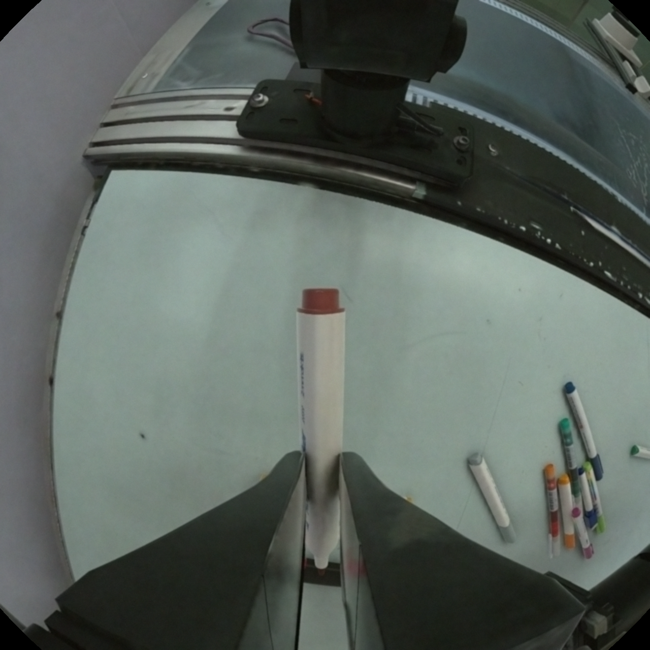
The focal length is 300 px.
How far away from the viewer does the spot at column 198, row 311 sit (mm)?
220 mm

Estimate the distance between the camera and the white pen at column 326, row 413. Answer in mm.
75 mm

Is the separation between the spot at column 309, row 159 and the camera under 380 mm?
Yes

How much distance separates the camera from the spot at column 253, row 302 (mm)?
220 mm

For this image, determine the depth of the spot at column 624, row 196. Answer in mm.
219 mm

